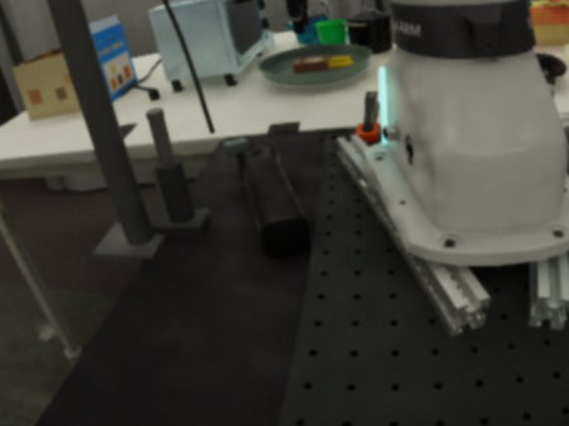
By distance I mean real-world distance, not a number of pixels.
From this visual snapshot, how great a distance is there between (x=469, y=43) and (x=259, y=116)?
500 mm

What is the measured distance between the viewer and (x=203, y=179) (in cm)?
51.2

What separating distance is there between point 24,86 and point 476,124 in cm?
109.0

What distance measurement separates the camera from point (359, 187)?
417 millimetres

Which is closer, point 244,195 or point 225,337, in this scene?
point 225,337

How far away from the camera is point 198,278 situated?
35.5cm

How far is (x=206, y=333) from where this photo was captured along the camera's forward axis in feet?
0.988

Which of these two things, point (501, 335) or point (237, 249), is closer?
point (501, 335)

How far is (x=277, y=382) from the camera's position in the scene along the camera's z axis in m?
0.260

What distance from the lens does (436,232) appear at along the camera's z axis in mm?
279

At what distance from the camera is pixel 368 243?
0.350 m

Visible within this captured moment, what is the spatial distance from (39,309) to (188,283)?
1488 mm

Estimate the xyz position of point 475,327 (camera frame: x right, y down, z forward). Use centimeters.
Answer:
(12.6, 7.4, 25.8)

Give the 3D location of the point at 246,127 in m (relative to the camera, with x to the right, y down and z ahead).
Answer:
(-0.061, -0.138, 0.691)

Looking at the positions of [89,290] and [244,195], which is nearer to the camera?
[244,195]

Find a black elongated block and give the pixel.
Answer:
(284, 215)

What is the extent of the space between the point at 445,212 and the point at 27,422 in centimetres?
132.7

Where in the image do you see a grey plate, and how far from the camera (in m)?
[285, 76], 0.793 m

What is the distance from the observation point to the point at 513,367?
227 mm
